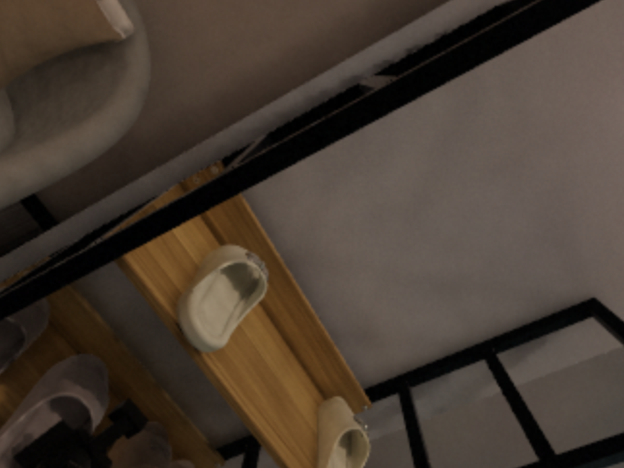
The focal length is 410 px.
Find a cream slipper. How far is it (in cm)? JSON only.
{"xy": [211, 310], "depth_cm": 55.0}
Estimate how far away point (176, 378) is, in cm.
89.6
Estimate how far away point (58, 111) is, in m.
1.045
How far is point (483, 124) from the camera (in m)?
0.682
